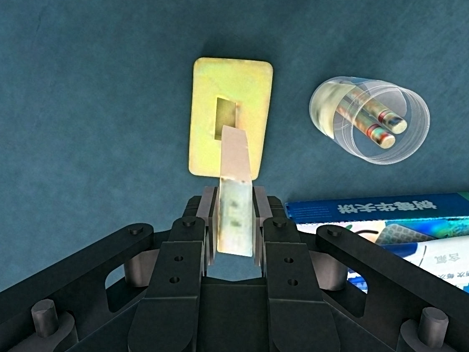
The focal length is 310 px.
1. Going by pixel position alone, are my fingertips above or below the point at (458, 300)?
Above
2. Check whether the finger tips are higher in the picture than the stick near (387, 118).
No
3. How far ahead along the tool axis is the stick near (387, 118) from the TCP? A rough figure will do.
10 cm
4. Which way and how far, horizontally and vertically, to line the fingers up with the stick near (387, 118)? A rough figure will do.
Right: 11 cm / up: 3 cm
